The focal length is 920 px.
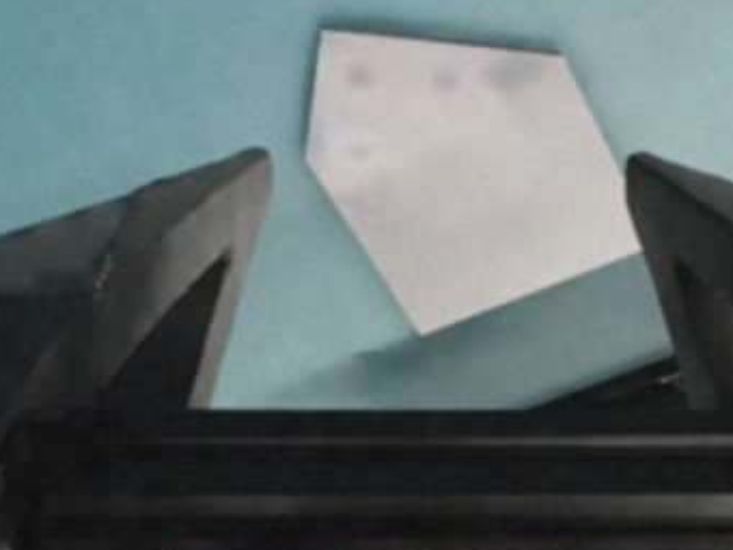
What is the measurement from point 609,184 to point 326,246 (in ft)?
0.250

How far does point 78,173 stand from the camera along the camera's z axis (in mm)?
236

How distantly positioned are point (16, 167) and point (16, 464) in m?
0.163

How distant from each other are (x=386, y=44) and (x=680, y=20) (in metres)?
0.067

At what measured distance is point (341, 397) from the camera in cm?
28.6

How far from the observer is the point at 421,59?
205 millimetres

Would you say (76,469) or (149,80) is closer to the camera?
(76,469)

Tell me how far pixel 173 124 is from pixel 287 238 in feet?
0.142

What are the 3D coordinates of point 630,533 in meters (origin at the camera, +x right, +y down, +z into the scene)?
(0.025, 0.024, 0.088)

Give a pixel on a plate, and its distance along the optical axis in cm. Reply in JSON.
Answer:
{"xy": [434, 203], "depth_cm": 23.1}

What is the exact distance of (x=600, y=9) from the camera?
7.83 inches

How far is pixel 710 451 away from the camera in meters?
0.090

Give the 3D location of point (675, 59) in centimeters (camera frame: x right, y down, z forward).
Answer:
(7.2, -5.0, 20.6)

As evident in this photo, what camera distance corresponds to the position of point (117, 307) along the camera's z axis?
3.96 inches

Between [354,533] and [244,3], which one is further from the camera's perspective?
[244,3]

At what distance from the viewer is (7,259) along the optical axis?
0.344 feet

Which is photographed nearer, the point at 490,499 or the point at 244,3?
the point at 490,499

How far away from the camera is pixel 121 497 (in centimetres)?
8.7
